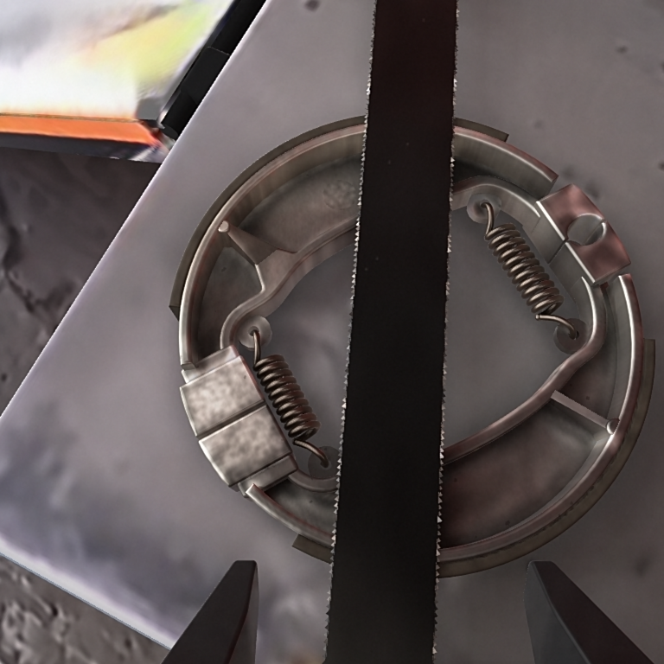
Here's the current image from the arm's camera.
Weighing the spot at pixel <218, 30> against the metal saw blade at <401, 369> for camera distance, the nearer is the metal saw blade at <401, 369>.
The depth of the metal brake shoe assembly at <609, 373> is 18.0 centimetres.
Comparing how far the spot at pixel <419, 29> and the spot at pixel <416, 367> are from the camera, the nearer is the spot at pixel <416, 367>.
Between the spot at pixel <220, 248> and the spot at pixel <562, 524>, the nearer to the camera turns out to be the spot at pixel <562, 524>.
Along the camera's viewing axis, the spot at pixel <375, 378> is 16.9 centimetres out.
